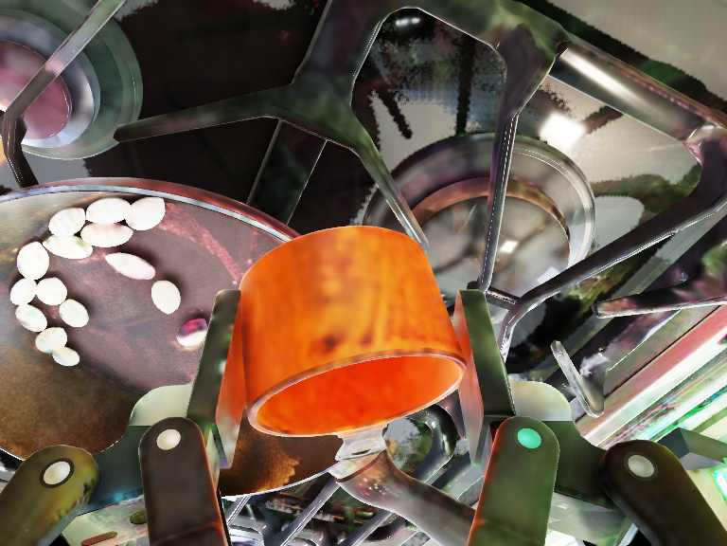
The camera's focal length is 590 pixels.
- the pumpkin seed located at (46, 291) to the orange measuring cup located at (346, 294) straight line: 7.6 inches
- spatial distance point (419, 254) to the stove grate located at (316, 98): 4.3 inches
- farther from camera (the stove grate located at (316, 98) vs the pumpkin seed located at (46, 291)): the pumpkin seed
